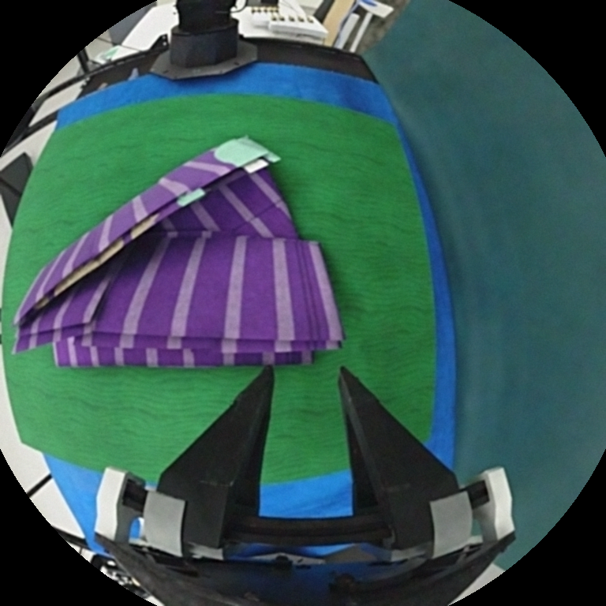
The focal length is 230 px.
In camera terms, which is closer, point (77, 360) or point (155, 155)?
point (77, 360)

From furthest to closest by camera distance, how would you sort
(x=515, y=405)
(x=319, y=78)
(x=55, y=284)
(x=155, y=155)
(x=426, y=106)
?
(x=319, y=78)
(x=426, y=106)
(x=515, y=405)
(x=155, y=155)
(x=55, y=284)

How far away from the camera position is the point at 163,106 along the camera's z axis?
0.509 ft

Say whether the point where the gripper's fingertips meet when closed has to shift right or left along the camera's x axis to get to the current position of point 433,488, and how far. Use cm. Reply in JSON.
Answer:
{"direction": "right", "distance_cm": 3.7}

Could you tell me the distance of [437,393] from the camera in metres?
0.303

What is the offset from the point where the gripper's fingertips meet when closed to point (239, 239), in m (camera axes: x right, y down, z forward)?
(-0.044, -0.079, 0.029)

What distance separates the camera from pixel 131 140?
0.145m

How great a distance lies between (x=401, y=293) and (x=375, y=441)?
15.7cm

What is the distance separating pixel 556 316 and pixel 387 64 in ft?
1.924

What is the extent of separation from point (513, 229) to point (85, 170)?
1.661 feet

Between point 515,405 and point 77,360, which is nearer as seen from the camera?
point 77,360

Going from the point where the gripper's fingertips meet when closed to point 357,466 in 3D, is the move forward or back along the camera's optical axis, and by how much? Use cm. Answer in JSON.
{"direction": "back", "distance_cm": 3.9}

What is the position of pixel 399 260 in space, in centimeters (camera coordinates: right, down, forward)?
(9.0, -3.9, 20.1)

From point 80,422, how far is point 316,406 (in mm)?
213

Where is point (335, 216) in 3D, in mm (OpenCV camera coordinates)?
(28, -74, 188)

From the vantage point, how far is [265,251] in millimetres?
147

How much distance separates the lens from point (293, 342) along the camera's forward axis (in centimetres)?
11.3

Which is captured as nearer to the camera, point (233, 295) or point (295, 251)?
point (233, 295)

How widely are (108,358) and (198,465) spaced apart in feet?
0.388

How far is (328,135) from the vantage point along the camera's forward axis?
0.197 meters

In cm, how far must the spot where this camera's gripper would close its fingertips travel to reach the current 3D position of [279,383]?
5.3

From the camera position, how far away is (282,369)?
16.6cm

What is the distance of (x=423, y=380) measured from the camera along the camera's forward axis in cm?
19.8

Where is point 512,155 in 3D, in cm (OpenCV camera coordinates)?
(27.8, -19.5, 17.1)

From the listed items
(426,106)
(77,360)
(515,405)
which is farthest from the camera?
(426,106)

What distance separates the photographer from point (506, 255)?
225 millimetres

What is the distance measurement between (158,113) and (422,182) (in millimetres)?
410
